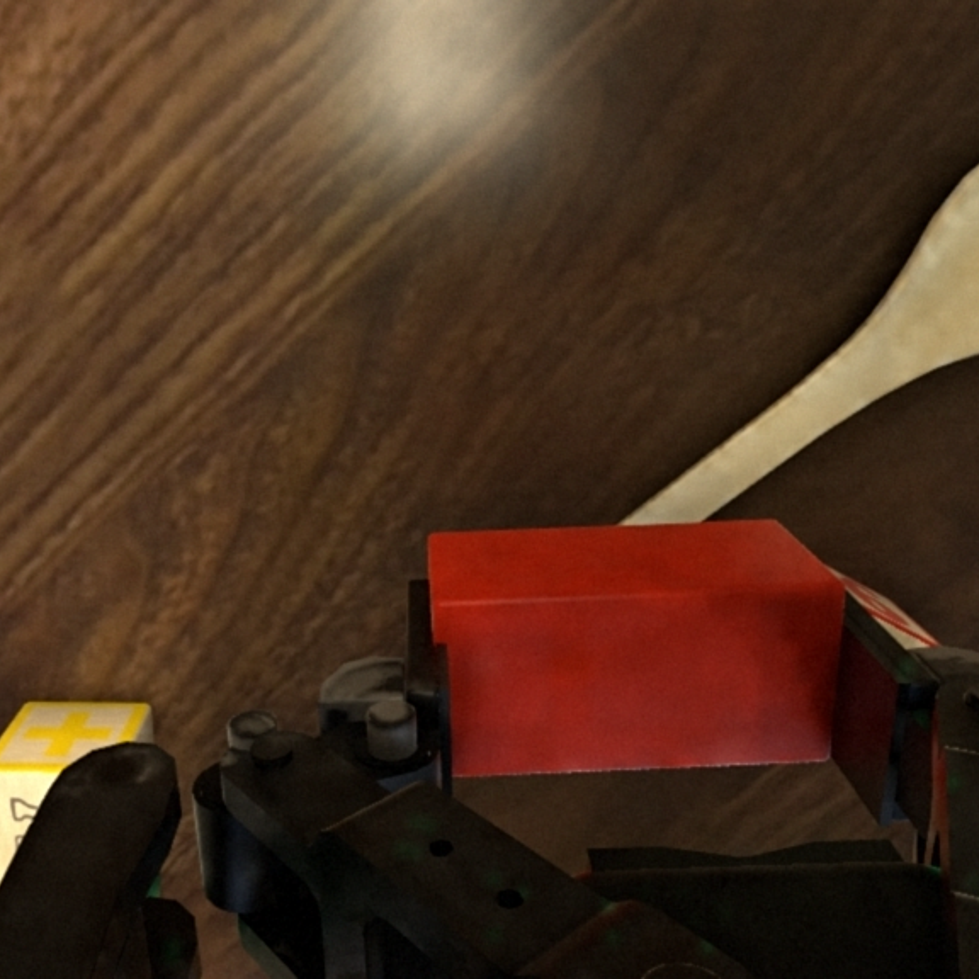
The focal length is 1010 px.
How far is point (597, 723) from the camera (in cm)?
14.9
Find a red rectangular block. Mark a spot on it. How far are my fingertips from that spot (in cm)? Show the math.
Where the fingertips would meet: at (603, 624), depth ~ 17.3 cm
Red rectangular block: at (658, 667), depth ~ 14.7 cm
Ahead = object depth - fingertip depth = 14.7 - 17.3 = -2.6 cm
Right of the fingertips ~ 0.3 cm
Down from the fingertips ~ 0.3 cm
Total distance = sqrt(ahead**2 + right**2 + down**2) = sqrt((-2.6)**2 + 0.3**2 + 0.3**2) = 2.6 cm
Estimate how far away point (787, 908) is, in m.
0.093
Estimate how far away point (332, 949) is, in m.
0.102
